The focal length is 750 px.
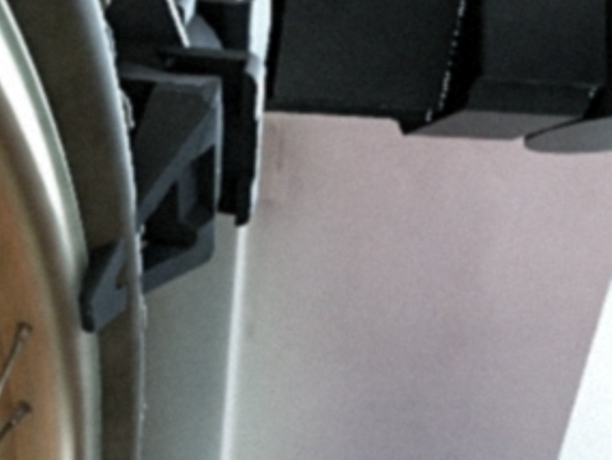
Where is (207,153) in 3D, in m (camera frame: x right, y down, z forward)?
(-0.034, -0.024, 0.249)

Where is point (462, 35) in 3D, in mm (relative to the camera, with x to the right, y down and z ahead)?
(76, -99, 435)

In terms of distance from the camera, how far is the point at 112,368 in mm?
236

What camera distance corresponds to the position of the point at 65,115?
0.173 m

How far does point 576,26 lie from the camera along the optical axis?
0.447 meters

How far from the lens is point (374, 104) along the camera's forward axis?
42.3 cm

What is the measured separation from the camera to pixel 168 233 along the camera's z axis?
259 mm

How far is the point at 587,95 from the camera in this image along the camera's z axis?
1.501 ft

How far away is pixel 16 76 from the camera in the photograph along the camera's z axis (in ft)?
0.490

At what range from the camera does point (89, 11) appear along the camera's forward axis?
16.1 cm

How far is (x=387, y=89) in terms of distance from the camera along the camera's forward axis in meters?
0.423

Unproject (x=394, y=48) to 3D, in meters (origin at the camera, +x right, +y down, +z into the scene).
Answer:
(0.040, -0.091, 0.418)

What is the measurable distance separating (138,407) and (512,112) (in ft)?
0.917
